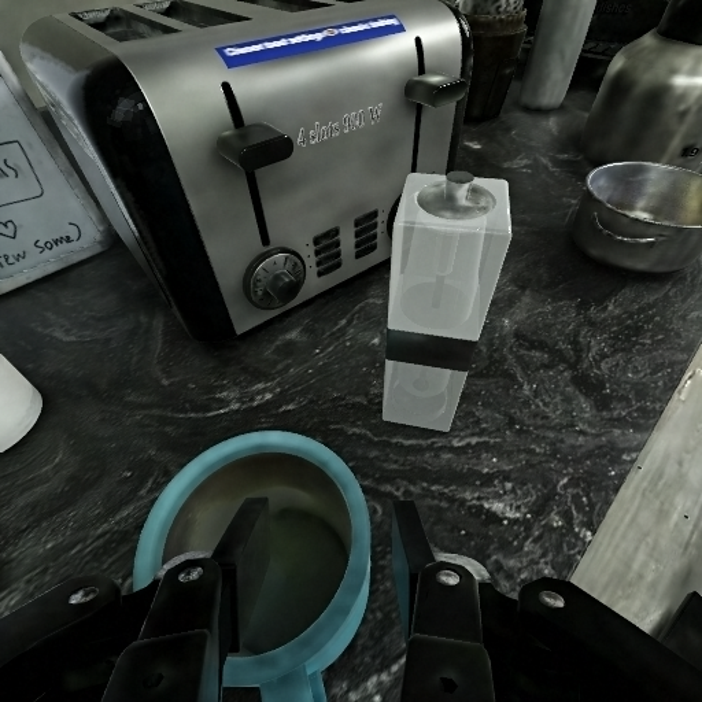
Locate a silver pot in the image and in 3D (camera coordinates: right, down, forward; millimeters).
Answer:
(609, 185), at (266, -170, 400)

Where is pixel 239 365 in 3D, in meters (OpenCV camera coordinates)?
(-0.087, 0.011, 0.304)

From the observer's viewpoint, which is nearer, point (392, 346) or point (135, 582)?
point (135, 582)

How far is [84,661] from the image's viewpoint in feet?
0.230

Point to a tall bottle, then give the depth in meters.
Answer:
[543,84], 0.606 meters

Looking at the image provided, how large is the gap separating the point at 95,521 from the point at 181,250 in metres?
0.169

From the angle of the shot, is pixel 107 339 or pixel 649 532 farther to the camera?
pixel 649 532

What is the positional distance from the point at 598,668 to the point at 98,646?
85 mm

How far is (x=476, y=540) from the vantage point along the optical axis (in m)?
0.216

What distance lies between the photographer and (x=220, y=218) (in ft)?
0.789

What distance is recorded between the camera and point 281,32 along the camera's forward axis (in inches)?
8.89

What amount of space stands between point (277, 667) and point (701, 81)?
0.610m

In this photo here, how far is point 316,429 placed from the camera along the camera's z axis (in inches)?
10.41

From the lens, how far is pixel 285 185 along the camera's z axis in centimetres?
25.5

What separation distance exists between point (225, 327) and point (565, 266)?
0.316 meters

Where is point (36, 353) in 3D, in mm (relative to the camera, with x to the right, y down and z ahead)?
(-258, 2, 319)

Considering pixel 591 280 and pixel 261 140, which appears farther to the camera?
pixel 591 280

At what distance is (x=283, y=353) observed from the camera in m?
0.311

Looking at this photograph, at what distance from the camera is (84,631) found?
0.069 meters
